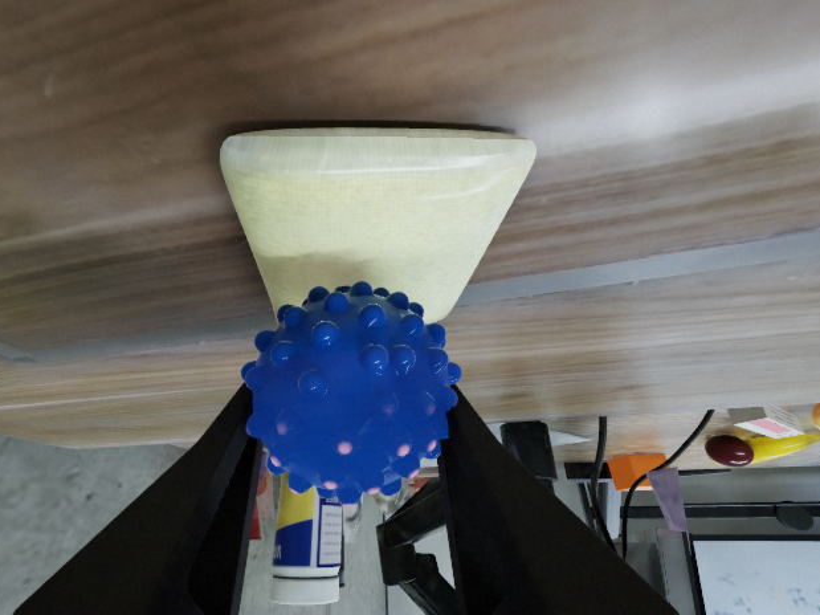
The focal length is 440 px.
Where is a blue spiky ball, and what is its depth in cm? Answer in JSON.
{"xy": [368, 390], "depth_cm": 10.1}
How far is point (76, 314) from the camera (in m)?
0.212
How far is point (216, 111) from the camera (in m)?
0.112
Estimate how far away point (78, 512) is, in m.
0.540
